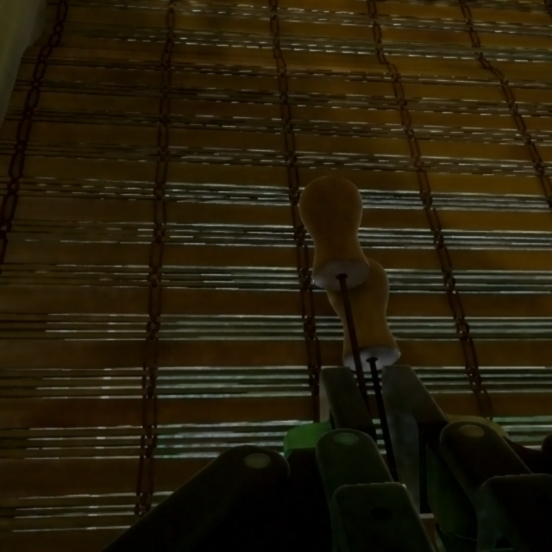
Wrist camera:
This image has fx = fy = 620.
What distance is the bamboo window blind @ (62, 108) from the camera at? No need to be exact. approximately 24 cm
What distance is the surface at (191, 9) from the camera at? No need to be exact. approximately 30 cm
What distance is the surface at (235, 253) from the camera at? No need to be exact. approximately 21 cm
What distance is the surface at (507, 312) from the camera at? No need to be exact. approximately 21 cm
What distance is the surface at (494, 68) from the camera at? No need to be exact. approximately 30 cm
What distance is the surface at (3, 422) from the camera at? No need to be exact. approximately 17 cm
